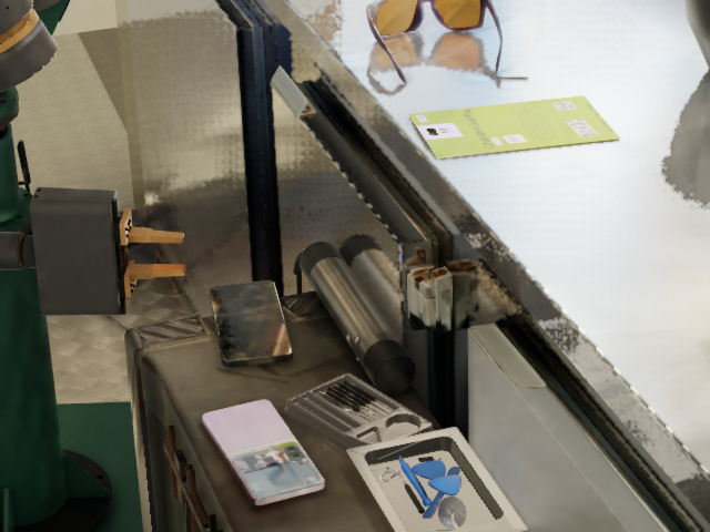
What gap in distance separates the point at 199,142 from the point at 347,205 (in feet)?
2.474

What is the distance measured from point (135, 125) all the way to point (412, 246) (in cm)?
160.0

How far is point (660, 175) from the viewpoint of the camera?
2.009 metres

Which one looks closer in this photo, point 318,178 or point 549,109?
point 549,109

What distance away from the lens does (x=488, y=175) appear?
201.0 centimetres

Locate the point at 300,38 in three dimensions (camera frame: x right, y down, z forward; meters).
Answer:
(-0.064, -0.266, 2.421)

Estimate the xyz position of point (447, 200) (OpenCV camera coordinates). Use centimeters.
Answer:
(9.0, -6.4, 201.0)

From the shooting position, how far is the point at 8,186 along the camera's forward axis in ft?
8.289

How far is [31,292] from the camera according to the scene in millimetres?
2592

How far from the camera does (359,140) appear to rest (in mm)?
2320

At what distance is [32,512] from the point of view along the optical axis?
2720 mm

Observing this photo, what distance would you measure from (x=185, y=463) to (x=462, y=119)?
17.72 inches

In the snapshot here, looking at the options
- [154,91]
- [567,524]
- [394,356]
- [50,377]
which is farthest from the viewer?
[154,91]

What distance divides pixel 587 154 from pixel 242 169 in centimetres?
78.4

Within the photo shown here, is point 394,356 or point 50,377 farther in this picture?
point 50,377

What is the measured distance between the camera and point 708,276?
5.984 ft

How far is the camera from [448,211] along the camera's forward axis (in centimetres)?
201.5

